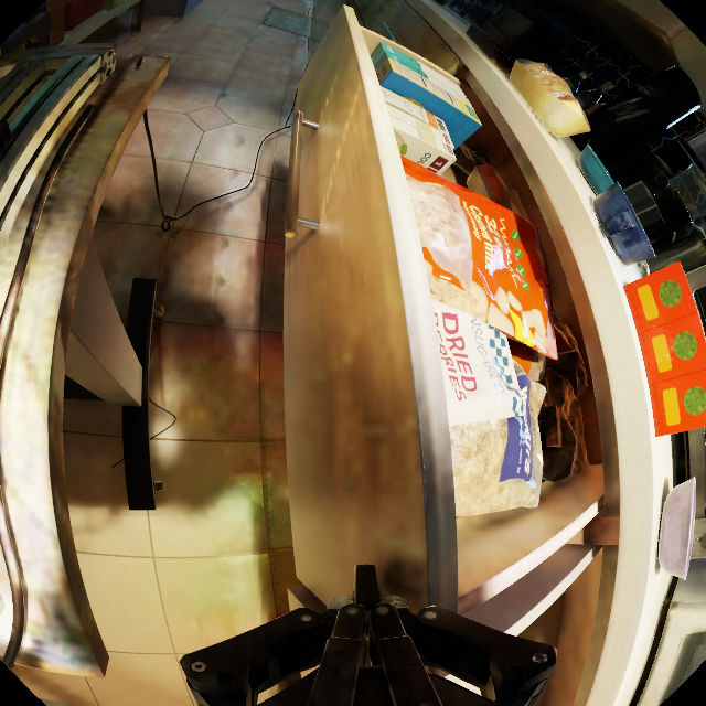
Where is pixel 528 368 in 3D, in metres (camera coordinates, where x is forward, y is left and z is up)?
(0.361, -0.219, -0.020)

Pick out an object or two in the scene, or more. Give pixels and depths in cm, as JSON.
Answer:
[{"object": "light purple bowl", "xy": [670, 530], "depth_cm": 17.1}, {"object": "dark blue container", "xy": [611, 213], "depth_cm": 26.7}]

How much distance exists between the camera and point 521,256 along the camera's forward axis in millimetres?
373

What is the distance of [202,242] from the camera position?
0.996 meters

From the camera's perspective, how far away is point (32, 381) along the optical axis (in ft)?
0.428

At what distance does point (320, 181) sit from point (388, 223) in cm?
14.9

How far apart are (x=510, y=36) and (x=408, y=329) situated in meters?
1.664

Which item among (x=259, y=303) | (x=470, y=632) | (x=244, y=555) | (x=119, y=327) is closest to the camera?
(x=470, y=632)

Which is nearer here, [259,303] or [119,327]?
[119,327]

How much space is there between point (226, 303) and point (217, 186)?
0.517 metres

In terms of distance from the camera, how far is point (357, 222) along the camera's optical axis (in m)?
0.196

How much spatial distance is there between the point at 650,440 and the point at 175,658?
1.239 m

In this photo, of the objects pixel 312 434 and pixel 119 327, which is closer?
pixel 312 434

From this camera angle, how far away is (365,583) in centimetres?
12.5

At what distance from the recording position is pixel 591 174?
0.346 m

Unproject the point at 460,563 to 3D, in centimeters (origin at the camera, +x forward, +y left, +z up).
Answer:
(19.3, -7.9, -15.4)

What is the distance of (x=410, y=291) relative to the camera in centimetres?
15.1

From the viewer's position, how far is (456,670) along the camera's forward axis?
0.251ft
